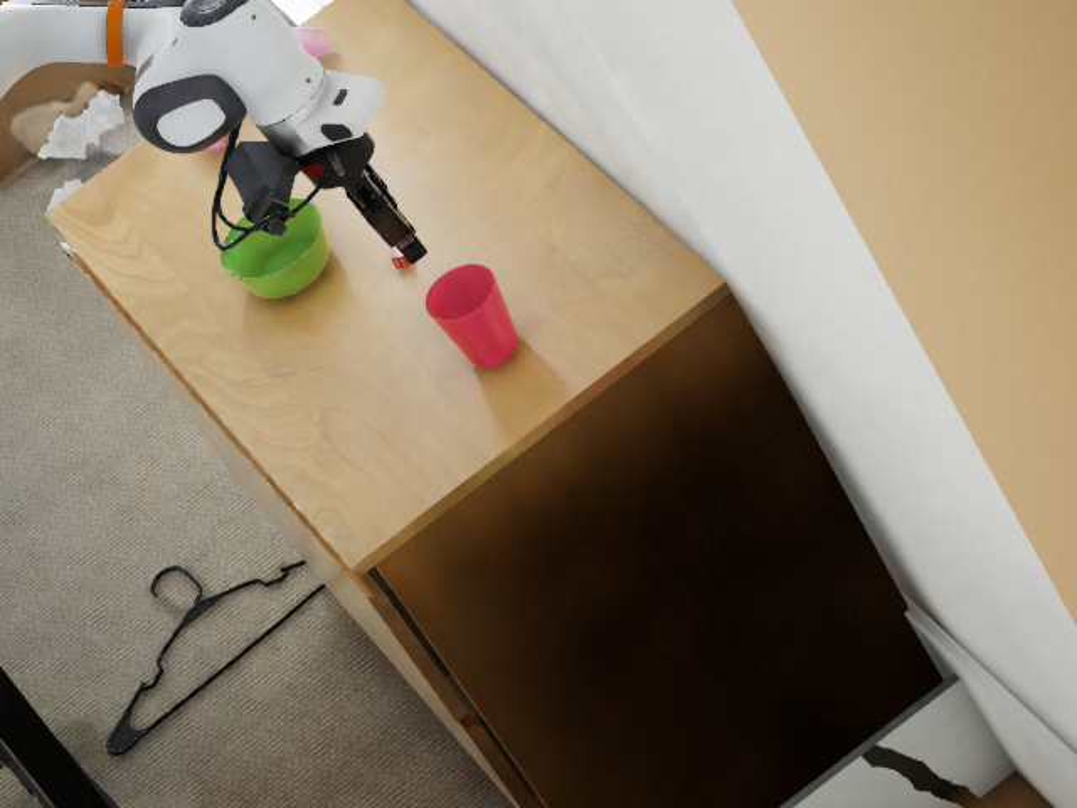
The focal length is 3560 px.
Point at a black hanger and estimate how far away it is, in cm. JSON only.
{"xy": [116, 741], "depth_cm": 461.5}
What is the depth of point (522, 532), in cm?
361.0
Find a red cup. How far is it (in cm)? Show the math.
Location: (461, 308)
Edge pixels: (449, 270), (496, 364)
Size in pixels = √((496 - 449)² + (364 - 270)²) = 105 px
Real size ≈ 10.7 cm
Distance = focal length · real size / size in pixels = 3560 · 10.7 / 105 = 362.8 cm
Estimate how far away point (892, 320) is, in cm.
301.1
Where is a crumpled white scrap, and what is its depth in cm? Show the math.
Location: (66, 132)
Edge pixels: (50, 156), (119, 96)
Size in pixels = √((119 - 50)² + (156 - 96)²) = 91 px
Real size ≈ 14.2 cm
Distance = focal length · real size / size in pixels = 3560 · 14.2 / 91 = 555.5 cm
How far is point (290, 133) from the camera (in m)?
3.46
